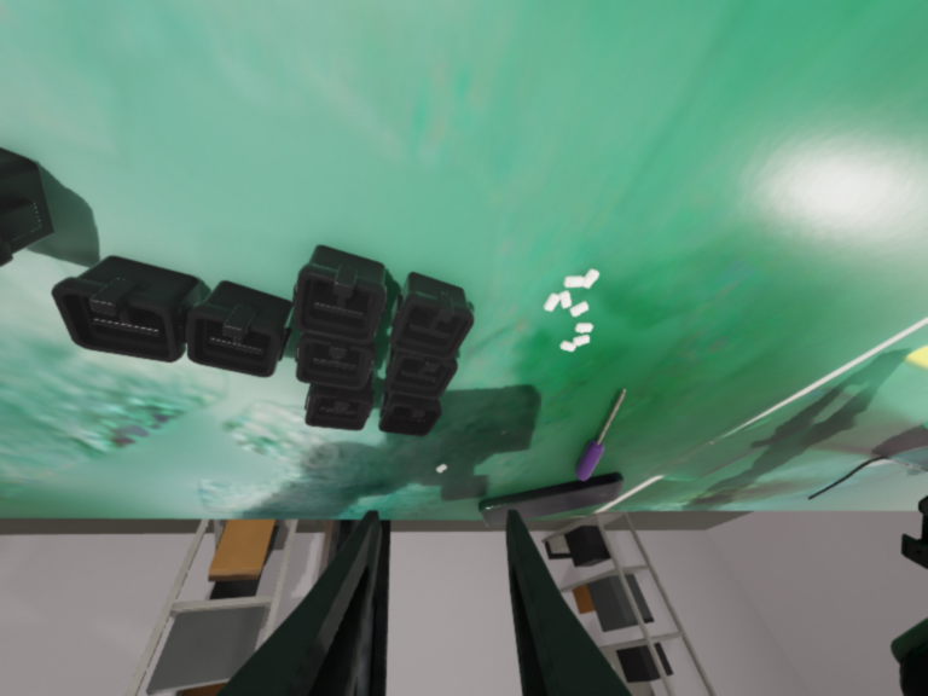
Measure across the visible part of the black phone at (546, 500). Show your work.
True size ≈ 16.1 cm
Endpoints: (481, 515), (623, 484)
Size in pixels = √((623 - 481)² + (515 - 484)²) = 145 px
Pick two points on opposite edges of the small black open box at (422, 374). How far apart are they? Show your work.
True size ≈ 3.1 cm
Endpoints: (385, 369), (450, 379)
Size in pixels = √((450 - 385)² + (379 - 369)²) = 66 px
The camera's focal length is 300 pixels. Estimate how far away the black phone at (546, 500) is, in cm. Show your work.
Distance from the camera = focal length × true size / size in pixels = 300 × 16.1 / 145 = 33.3 cm
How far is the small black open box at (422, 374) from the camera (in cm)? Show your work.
Distance from the camera = focal length × true size / size in pixels = 300 × 3.1 / 66 = 14.1 cm
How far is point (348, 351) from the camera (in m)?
0.142
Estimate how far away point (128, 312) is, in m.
0.105
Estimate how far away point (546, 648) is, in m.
0.061
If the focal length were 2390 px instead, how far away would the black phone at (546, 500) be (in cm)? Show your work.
Distance from the camera = focal length × true size / size in pixels = 2390 × 16.1 / 145 = 265.4 cm
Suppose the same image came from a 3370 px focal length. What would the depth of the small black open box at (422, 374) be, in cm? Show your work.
Distance from the camera = focal length × true size / size in pixels = 3370 × 3.1 / 66 = 158.3 cm
